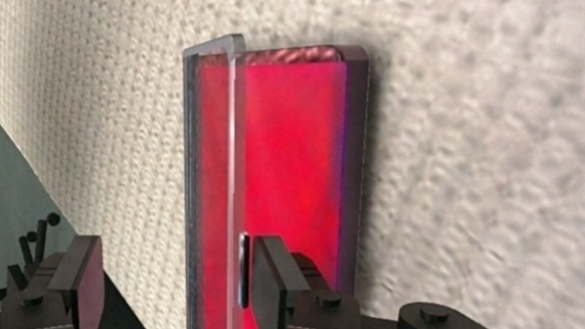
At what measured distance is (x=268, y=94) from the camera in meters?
0.191

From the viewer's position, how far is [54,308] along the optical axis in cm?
10.1

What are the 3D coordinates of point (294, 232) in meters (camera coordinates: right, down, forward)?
(0.000, 0.022, 0.190)

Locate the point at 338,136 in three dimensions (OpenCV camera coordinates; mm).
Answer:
(12, -8, 172)

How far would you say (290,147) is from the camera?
0.186m

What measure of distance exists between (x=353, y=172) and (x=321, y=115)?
0.020 m

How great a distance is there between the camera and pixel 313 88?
177 mm

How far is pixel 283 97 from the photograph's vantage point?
186 mm

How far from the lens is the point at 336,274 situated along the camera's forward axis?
7.03 inches

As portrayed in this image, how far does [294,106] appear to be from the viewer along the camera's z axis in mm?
183

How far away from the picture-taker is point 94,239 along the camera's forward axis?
140 millimetres

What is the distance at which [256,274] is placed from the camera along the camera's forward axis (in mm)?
149

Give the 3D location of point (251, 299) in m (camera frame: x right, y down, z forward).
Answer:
(-0.012, 0.037, 0.157)
